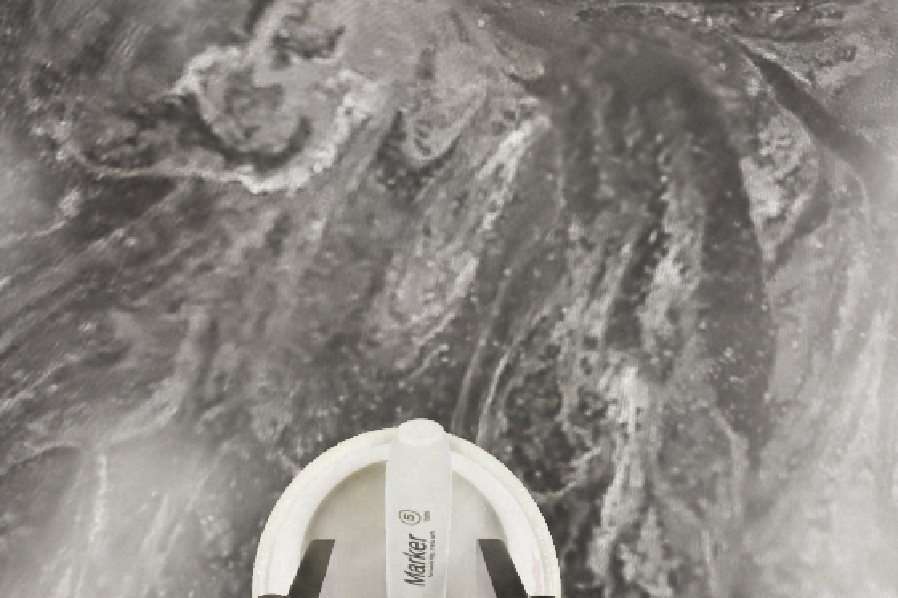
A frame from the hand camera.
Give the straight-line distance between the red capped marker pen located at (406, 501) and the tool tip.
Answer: approx. 4.7 cm
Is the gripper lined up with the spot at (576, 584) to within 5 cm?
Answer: no
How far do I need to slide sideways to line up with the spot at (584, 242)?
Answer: 9.4 cm to the right
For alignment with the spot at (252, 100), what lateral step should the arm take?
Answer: 8.3 cm to the left
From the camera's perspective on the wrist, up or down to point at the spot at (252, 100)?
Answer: up
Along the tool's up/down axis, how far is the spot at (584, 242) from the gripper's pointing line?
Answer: 10.4 cm up
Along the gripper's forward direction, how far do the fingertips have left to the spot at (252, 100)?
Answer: approx. 20.9 cm
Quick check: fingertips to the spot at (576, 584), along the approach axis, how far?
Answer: approx. 13.4 cm
